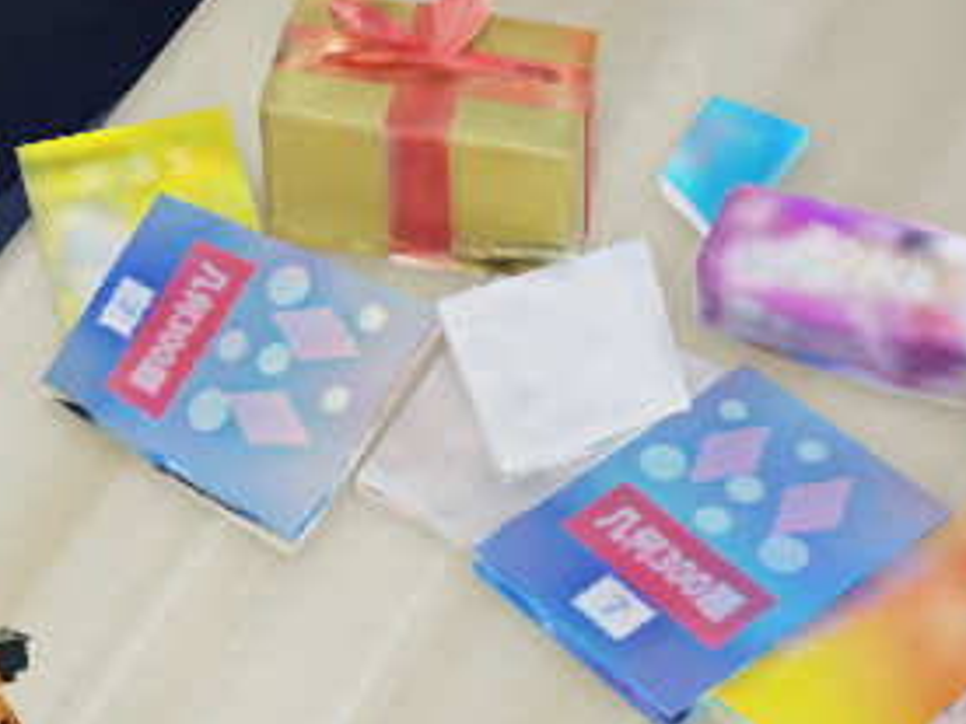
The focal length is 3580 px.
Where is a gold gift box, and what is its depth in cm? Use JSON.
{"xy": [411, 148], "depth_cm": 221.7}
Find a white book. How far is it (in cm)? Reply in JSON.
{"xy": [537, 341], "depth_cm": 220.6}
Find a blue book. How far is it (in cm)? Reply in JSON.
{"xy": [680, 564], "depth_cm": 208.3}
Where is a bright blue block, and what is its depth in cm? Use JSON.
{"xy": [719, 141], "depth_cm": 233.0}
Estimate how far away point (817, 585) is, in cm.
206.7
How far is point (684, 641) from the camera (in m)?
2.044
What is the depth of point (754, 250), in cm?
221.0
